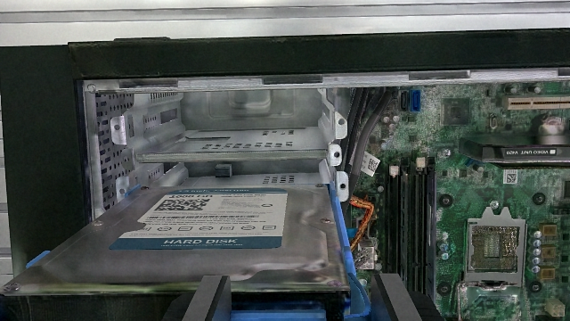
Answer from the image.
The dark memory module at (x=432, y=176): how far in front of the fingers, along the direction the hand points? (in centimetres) 28.8 centimetres
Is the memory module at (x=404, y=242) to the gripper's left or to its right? right
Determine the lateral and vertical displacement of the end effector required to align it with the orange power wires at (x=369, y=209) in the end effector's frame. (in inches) right 2.1 inches and down 1.7 inches
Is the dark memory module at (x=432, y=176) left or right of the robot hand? right
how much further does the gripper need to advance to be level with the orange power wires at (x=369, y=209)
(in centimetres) 28.7 centimetres
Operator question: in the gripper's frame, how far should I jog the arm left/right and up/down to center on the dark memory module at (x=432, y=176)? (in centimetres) right 10.2 centimetres and down 1.5 centimetres
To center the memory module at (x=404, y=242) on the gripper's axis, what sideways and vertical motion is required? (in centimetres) right 8.1 centimetres and down 6.6 centimetres
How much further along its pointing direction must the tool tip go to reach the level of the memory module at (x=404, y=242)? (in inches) 11.0 inches
